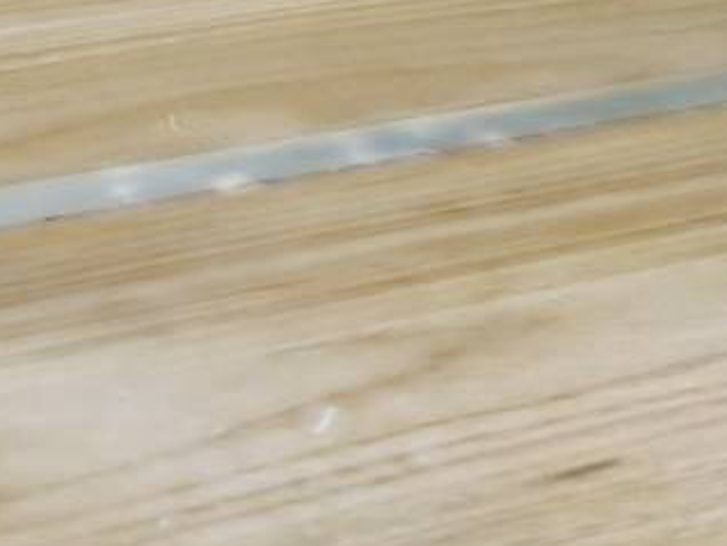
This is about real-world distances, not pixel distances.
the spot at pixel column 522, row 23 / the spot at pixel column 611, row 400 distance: 19 cm.
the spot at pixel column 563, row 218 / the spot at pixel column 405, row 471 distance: 11 cm.
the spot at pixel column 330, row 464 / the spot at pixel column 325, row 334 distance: 5 cm.
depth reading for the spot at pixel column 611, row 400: 37 cm.
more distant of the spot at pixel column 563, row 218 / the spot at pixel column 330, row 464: The spot at pixel column 563, row 218.
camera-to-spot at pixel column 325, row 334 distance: 39 cm.
